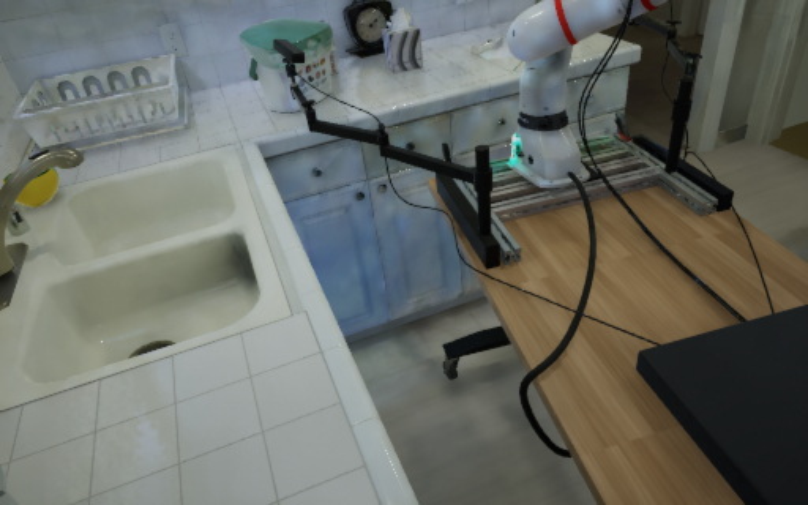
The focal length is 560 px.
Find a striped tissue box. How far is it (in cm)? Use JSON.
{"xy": [411, 57], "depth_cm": 195.9}
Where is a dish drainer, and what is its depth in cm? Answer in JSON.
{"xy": [172, 123], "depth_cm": 177.6}
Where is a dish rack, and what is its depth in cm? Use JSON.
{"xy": [138, 104], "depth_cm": 170.9}
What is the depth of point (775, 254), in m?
1.14
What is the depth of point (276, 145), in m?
1.64
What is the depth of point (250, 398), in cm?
82.4
